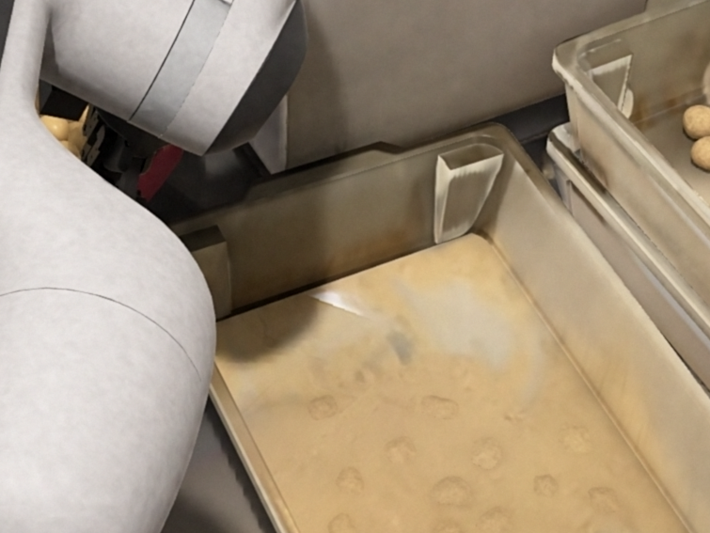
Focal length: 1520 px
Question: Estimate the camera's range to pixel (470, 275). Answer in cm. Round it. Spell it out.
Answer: One hundred twenty centimetres.

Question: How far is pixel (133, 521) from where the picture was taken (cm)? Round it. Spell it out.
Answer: Fifty-seven centimetres.

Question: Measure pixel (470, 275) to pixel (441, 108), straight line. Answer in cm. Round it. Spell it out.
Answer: Thirteen centimetres.

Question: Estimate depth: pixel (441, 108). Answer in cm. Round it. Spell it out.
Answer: One hundred twenty centimetres.

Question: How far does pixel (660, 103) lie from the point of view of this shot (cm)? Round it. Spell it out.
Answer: One hundred twenty-one centimetres.

